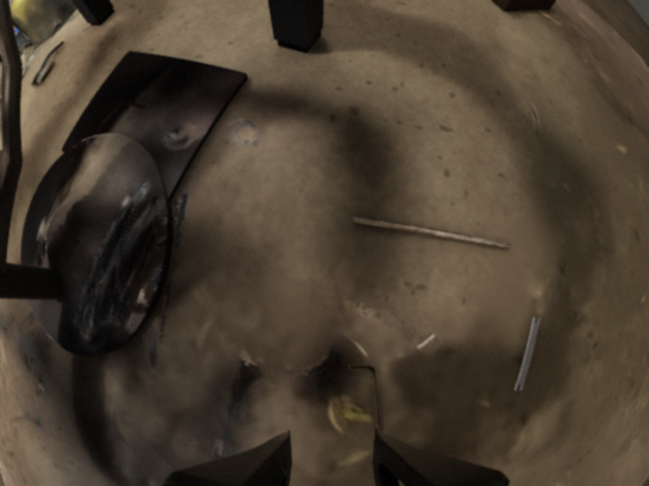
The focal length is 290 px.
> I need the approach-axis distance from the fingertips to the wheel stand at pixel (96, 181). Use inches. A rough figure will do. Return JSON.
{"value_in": 6}
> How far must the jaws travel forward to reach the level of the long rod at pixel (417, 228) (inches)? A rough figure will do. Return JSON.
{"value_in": 7}
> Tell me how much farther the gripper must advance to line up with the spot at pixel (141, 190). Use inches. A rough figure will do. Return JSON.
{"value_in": 6}
